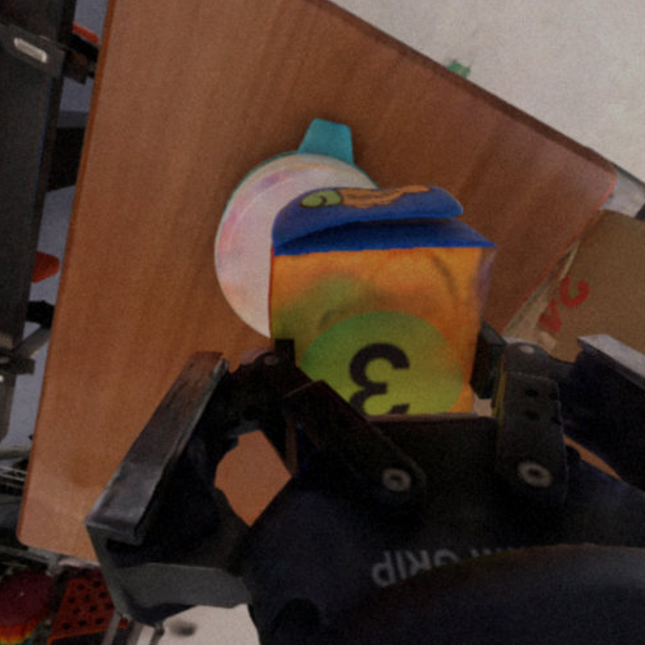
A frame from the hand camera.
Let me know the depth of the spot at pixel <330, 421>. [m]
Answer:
0.086 metres
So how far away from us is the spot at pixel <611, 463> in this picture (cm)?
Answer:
11.3 centimetres
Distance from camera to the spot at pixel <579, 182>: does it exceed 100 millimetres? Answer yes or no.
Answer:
yes
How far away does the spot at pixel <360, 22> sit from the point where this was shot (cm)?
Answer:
23.6 centimetres
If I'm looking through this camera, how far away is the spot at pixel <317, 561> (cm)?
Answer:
6.5 centimetres
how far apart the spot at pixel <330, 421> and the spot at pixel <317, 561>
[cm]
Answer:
2.8 centimetres
